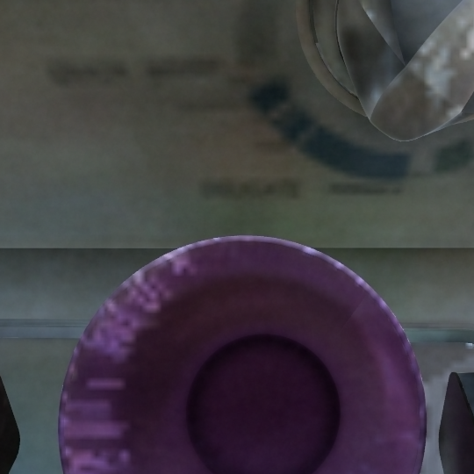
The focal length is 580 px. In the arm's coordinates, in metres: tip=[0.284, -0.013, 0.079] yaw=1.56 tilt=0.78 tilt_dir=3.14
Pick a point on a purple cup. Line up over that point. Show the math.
Purple cup: at (170, 434)
Going straight down, the gripper lands at: (255, 380)
Gap right in the image ≈ -0.026 m
Gap up in the image ≈ -0.018 m
Image right, in the arm's axes = (cos(yaw), sin(yaw)) = (cos(1.56), sin(1.56)) = (0.011, 1.000)
Image up, in the arm's axes = (-sin(yaw), cos(yaw)) = (-1.000, 0.011)
Move = gap right * image right + gap up * image up = -0.026 * (0.011, 1.000) + (-0.018) * (-1.000, 0.011) = (0.018, -0.026) m
Goal = tip + move = (0.284, -0.013) + (0.018, -0.026) = (0.302, -0.039) m
Length of the move = sqrt(0.018^2 + (-0.026)^2) = 0.032 m
Already lined up (within 0.02 m)? 0.032 >= 0.02, so no
